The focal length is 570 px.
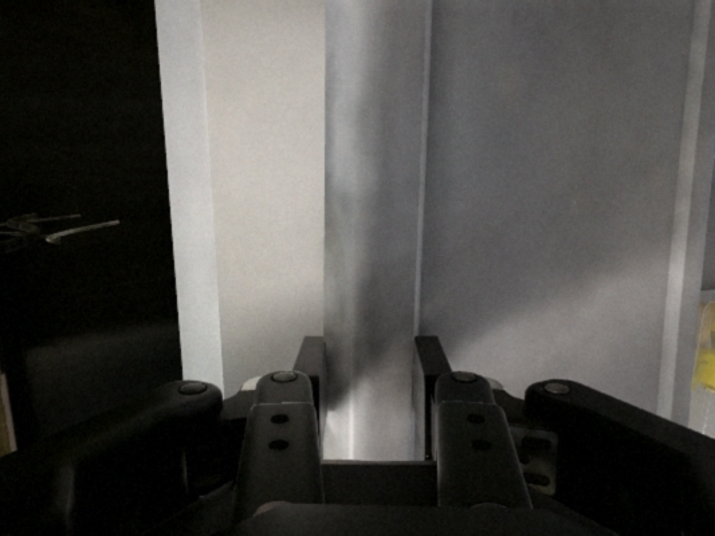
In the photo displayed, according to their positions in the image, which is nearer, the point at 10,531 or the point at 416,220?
the point at 10,531

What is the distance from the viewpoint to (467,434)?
9.0 cm

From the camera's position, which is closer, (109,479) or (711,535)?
(711,535)

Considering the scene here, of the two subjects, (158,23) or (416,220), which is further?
(158,23)

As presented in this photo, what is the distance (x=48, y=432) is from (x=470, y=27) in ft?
4.47

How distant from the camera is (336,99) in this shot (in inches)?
5.73

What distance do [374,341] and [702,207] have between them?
18.7 centimetres

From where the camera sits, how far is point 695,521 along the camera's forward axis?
0.256 ft

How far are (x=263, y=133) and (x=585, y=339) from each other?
17.9 centimetres

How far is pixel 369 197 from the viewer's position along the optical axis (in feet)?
0.48

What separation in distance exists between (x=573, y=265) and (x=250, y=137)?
0.17 m

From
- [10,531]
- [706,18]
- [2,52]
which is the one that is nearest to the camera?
[10,531]

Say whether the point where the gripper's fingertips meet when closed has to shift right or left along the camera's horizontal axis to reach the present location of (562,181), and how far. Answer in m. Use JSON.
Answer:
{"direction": "right", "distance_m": 0.068}

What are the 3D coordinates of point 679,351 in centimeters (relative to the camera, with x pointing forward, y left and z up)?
(26.4, -14.8, -3.9)

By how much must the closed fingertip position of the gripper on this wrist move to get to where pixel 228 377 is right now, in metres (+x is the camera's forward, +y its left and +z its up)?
(0.130, 0.072, -0.028)

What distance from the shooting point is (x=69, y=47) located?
115.0 cm

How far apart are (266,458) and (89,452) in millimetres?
33

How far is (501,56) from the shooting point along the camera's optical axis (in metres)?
0.17

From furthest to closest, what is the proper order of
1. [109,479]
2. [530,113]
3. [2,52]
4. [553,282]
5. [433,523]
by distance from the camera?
[2,52], [553,282], [530,113], [109,479], [433,523]

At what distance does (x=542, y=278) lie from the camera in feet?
0.67

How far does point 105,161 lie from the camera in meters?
1.22

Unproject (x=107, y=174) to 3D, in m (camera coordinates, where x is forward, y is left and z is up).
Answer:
(1.226, 0.532, 0.199)

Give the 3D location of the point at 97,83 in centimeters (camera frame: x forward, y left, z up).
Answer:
(118.7, 53.7, 38.0)

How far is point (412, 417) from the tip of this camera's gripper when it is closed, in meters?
0.02

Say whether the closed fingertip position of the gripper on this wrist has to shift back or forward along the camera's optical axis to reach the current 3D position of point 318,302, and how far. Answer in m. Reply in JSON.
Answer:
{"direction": "forward", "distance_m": 0.150}

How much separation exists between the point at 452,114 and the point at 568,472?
99mm

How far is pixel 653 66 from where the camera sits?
224mm
